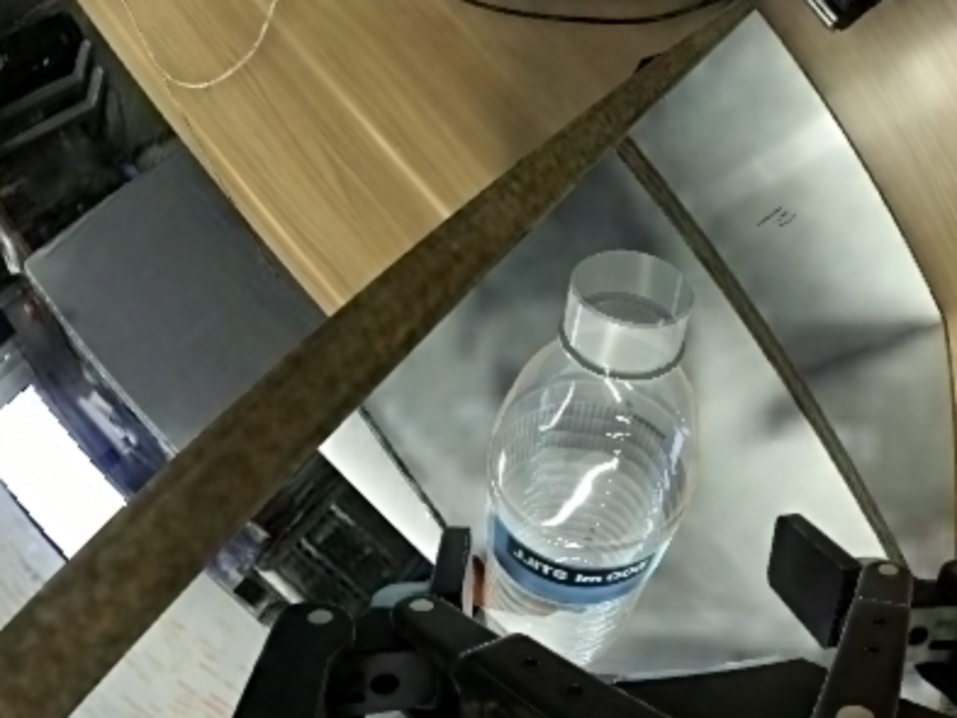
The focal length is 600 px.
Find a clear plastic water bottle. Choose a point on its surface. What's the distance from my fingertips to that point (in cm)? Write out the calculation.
Where the fingertips would meet: pixel (622, 537), depth ≈ 15.9 cm
Clear plastic water bottle: pixel (558, 561), depth ≈ 16.3 cm
Ahead = object depth - fingertip depth = 16.3 - 15.9 = 0.4 cm
Right of the fingertips ≈ -1.7 cm
Down from the fingertips ≈ 0.8 cm
Total distance = √(ahead² + right² + down²) = √(0.4² + (-1.7)² + 0.8²) = 1.9 cm
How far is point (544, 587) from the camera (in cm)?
17.8
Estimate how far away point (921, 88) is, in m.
0.331
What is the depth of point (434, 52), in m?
0.523
